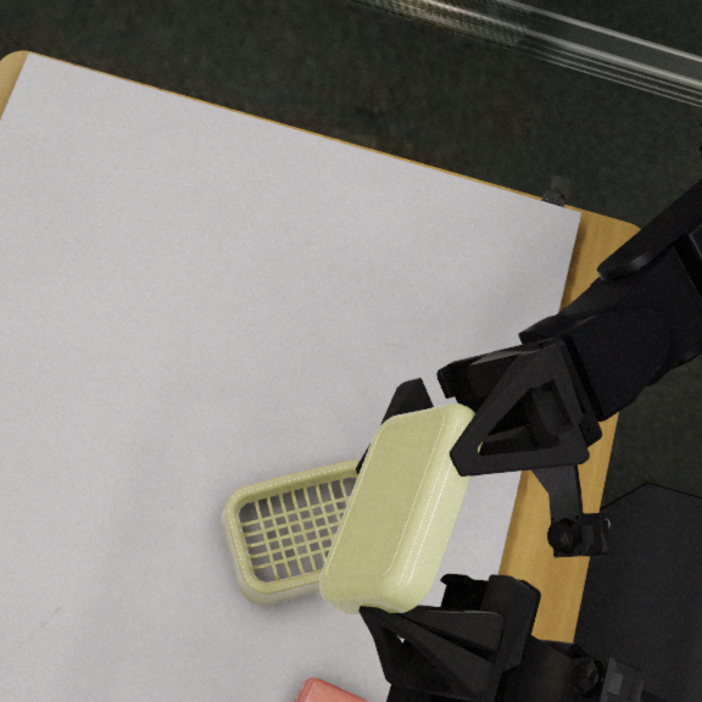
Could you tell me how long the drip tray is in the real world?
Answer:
Approximately 4.6 inches
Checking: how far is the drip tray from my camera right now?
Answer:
Approximately 29.9 inches
